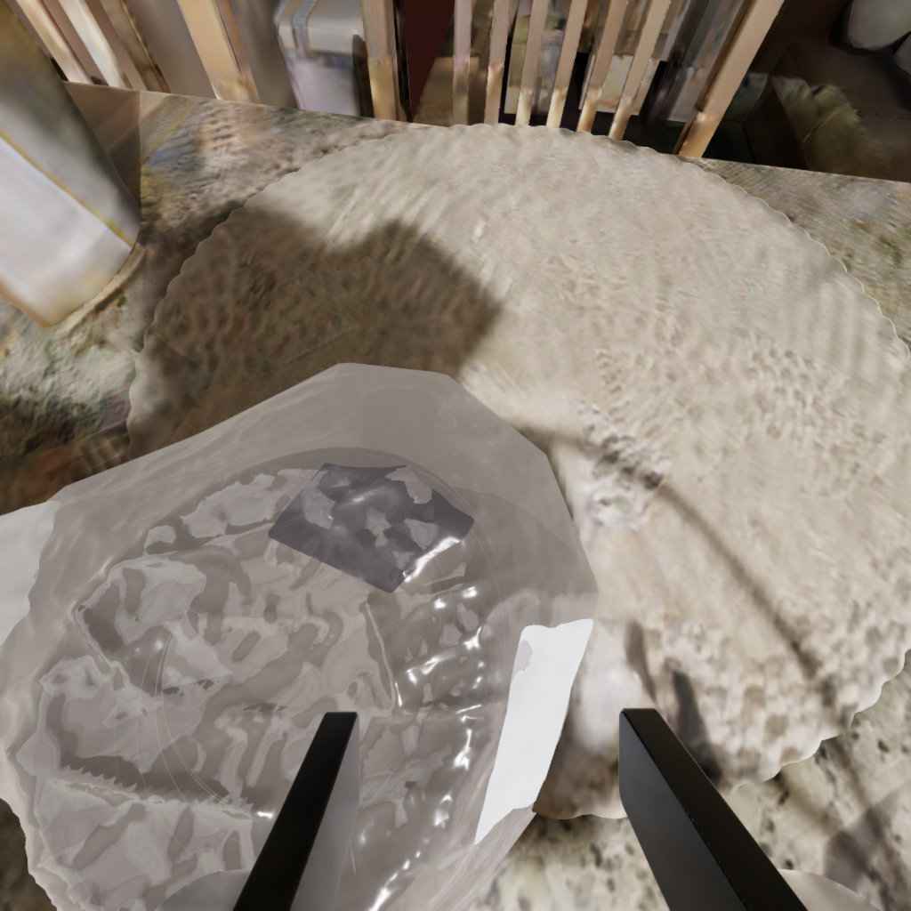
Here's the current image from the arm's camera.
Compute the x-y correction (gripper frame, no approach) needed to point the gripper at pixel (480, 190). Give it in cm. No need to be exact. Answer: right: 1, then up: 23
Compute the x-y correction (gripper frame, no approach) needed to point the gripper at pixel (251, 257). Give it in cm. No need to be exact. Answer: left: 12, then up: 17
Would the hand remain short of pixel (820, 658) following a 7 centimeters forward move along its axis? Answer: no
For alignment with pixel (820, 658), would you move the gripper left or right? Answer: right
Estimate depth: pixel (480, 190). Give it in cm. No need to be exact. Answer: 21
